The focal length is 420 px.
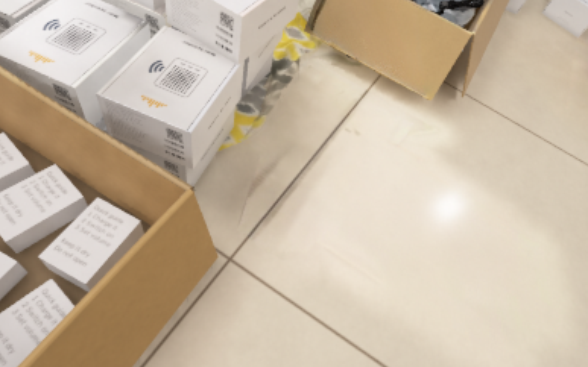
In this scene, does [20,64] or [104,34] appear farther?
[104,34]

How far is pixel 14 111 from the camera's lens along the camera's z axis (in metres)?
0.596

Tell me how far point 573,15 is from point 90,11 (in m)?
1.239

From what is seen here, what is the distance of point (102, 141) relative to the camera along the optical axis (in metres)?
0.506

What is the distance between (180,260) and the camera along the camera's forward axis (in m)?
0.515

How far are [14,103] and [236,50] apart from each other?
0.294 meters

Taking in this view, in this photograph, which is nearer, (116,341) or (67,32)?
(116,341)

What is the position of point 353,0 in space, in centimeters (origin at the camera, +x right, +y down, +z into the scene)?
(11.9, -36.2, 79.4)

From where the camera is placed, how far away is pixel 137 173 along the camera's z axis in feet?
1.714

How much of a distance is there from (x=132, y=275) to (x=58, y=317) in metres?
0.154

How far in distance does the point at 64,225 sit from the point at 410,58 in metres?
0.656

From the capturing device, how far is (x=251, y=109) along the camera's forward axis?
79.3 centimetres

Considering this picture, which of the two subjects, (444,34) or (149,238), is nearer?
(149,238)

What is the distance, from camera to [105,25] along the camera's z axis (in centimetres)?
60.7

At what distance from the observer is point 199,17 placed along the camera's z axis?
0.582m

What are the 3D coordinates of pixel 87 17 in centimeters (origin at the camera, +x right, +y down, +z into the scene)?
(-29.1, -23.8, 60.8)

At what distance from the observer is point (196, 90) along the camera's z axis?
1.879ft

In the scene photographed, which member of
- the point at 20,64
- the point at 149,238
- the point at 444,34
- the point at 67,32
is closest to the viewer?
the point at 149,238

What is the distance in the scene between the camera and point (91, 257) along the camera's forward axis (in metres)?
0.564

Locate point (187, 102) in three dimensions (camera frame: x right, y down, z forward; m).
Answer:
(-0.138, -0.108, 0.560)

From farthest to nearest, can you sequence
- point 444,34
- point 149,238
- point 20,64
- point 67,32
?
point 444,34
point 67,32
point 20,64
point 149,238

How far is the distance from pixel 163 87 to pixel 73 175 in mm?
219

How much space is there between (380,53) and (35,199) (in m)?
0.633
